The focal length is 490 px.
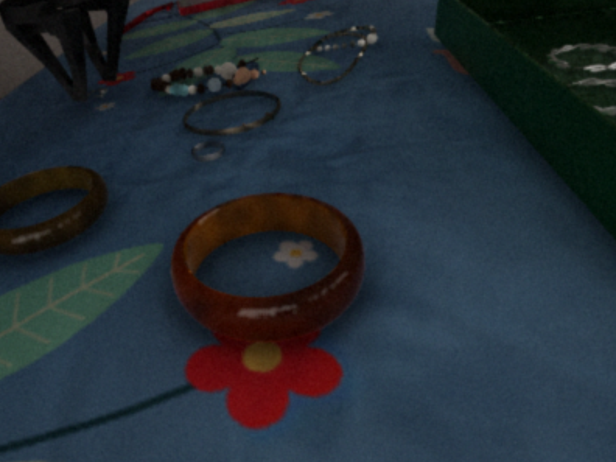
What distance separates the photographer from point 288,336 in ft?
0.54

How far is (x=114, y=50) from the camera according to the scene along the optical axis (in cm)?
39.1

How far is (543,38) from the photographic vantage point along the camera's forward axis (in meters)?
0.39

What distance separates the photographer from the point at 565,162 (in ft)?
0.79

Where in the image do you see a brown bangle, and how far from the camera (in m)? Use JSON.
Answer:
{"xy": [16, 245], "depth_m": 0.205}

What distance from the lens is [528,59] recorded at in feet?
0.89

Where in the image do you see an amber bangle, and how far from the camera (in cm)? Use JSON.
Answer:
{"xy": [249, 210], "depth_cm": 21.0}

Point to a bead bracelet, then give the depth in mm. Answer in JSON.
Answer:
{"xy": [226, 73], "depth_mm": 390}

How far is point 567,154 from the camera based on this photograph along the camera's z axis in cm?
24.0

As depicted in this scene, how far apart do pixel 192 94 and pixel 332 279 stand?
0.863 ft

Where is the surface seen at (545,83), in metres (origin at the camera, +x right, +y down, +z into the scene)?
(0.104, -0.068, 0.255)

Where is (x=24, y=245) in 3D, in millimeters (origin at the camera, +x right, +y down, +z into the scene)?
(-135, 7, 206)

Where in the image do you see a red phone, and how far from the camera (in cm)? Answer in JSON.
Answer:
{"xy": [184, 3], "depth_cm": 63.8}

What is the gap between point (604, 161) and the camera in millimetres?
215

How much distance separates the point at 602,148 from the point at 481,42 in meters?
0.14

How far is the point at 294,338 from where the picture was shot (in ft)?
0.55
